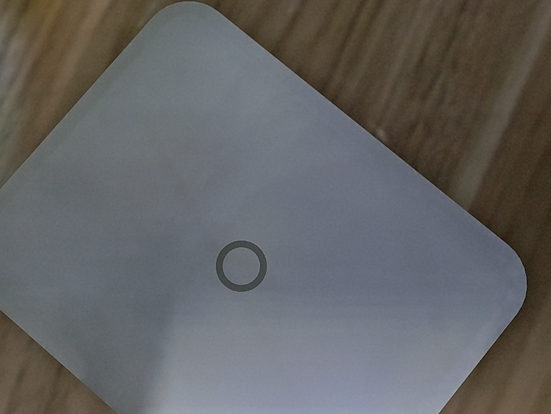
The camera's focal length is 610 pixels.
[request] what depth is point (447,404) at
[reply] 0.147 metres
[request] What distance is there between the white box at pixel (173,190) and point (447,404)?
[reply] 0.084 metres
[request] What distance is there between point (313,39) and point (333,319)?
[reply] 0.075 metres
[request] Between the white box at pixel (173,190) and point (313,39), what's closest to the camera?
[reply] the white box at pixel (173,190)
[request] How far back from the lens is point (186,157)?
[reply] 0.125 metres
